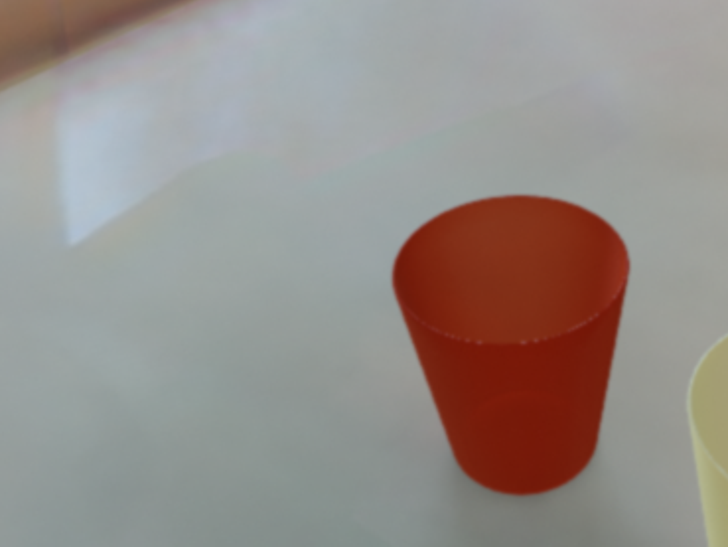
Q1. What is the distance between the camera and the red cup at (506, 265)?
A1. The depth of the red cup at (506, 265) is 0.367 metres.

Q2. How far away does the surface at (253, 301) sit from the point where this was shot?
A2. The image puts the surface at (253, 301) at a depth of 0.461 metres.

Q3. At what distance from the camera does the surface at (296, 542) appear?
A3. The surface at (296, 542) has a depth from the camera of 0.357 metres.

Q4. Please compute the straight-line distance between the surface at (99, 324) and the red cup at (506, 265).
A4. The distance of the surface at (99, 324) from the red cup at (506, 265) is about 0.193 metres.

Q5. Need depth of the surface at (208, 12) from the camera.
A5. The image puts the surface at (208, 12) at a depth of 0.717 metres.

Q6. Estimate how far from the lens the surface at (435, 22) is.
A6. The depth of the surface at (435, 22) is 0.659 metres.

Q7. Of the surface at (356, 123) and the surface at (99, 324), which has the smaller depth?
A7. Of the surface at (356, 123) and the surface at (99, 324), nearest the camera position is the surface at (99, 324).

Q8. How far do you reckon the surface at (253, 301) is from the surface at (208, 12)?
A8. The segment joining the surface at (253, 301) and the surface at (208, 12) has a length of 0.327 metres.

